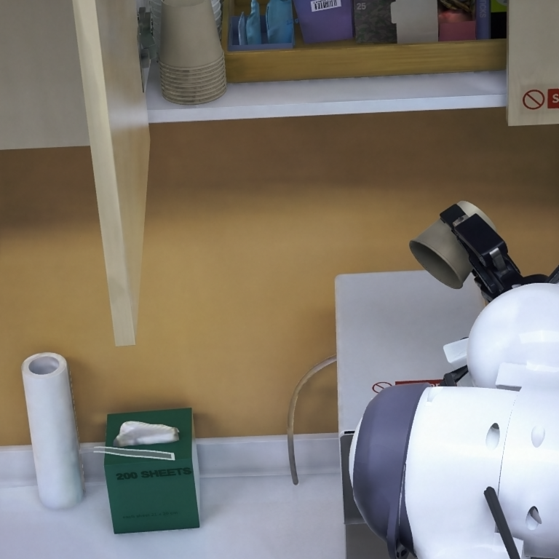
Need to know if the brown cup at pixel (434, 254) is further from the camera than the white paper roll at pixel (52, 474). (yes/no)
no
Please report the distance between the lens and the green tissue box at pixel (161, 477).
2.31 meters
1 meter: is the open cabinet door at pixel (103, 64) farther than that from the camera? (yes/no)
yes
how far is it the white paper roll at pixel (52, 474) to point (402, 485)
1.29 meters
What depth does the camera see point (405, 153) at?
2.21 meters
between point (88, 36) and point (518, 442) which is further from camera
point (88, 36)
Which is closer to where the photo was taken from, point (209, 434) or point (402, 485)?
point (402, 485)
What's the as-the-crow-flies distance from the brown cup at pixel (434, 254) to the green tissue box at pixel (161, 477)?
0.65 meters
